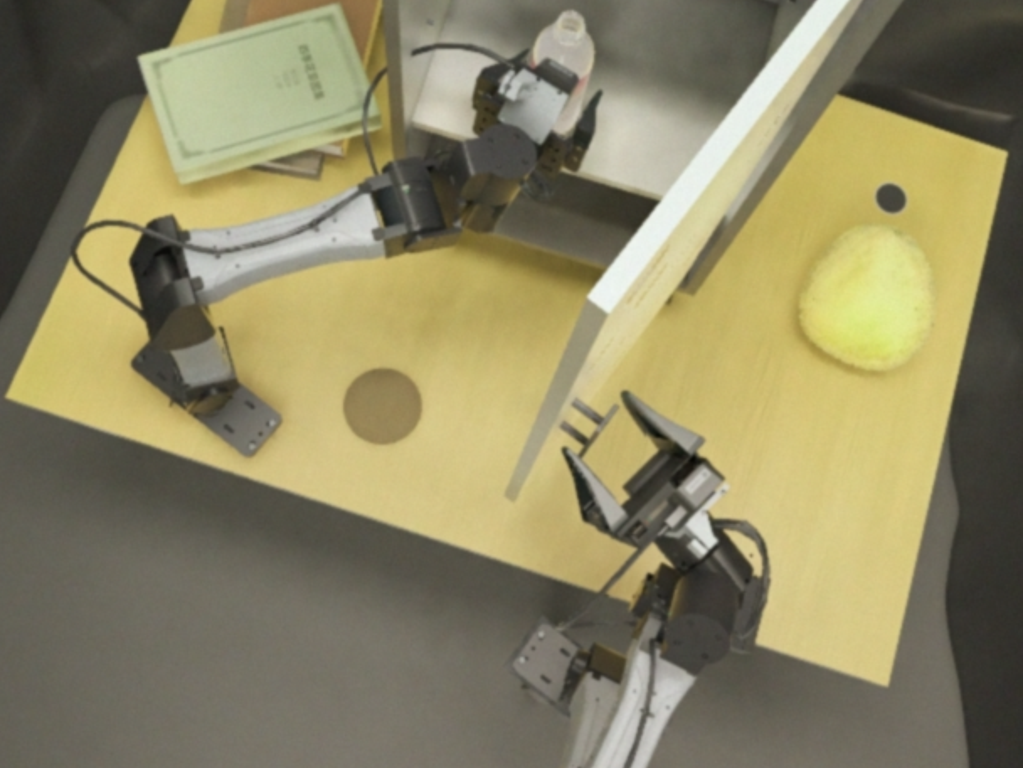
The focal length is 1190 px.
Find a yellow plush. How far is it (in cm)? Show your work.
Position in the image: (850, 280)
Edge pixels: (835, 358), (910, 237)
Size in pixels = √((910 − 835)² + (358 − 237)²) = 142 px
Actual size ≈ 19.2 cm
Depth = focal length × actual size ÷ size in pixels = 1190 × 19.2 ÷ 142 = 160.9 cm
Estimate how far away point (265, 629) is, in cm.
220.3
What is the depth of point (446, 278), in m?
1.621
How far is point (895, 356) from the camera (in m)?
1.558
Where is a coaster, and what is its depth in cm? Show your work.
Position in the image: (392, 400)
Edge pixels: (343, 406), (422, 406)
Size in pixels = 422 − 343 = 79 px
Actual size ≈ 10.3 cm
Depth = focal length × actual size ÷ size in pixels = 1190 × 10.3 ÷ 79 = 155.2 cm
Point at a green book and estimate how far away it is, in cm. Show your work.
Position in the image: (246, 110)
Edge pixels: (158, 121), (361, 63)
Size in pixels = √((361 − 158)² + (121 − 63)²) = 211 px
Actual size ≈ 26.8 cm
Depth = focal length × actual size ÷ size in pixels = 1190 × 26.8 ÷ 211 = 151.1 cm
